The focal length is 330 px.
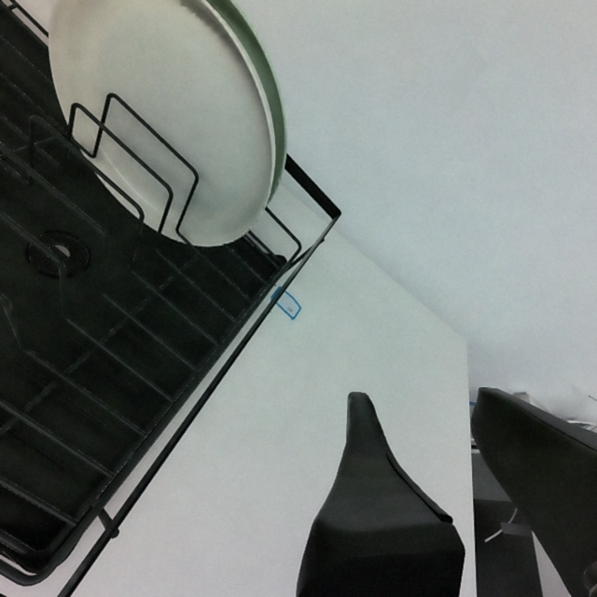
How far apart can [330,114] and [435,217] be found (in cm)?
18.7

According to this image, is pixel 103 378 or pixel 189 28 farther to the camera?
pixel 103 378

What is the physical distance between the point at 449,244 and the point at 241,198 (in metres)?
0.32

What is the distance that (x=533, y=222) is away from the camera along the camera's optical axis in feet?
1.31

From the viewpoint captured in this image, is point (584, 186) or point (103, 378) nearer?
point (103, 378)

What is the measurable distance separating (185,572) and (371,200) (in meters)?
0.43

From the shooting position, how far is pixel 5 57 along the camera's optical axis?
28.8 centimetres

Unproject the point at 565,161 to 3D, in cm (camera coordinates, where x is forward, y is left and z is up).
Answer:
(34.2, -27.9, 14.3)

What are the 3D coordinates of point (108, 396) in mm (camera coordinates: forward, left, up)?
(238, 137, -71)

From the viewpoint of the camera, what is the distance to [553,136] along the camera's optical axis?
329 millimetres

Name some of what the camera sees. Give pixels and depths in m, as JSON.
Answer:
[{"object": "black dish rack", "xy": [103, 514], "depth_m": 0.155}]

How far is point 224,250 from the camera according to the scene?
348 millimetres

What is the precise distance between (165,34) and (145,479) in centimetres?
25.7

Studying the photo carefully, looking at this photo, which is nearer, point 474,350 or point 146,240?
point 146,240

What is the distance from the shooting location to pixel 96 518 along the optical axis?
0.717 feet

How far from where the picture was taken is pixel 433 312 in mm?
570

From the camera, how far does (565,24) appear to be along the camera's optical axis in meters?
0.27

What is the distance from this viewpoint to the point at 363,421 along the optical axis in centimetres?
9.1
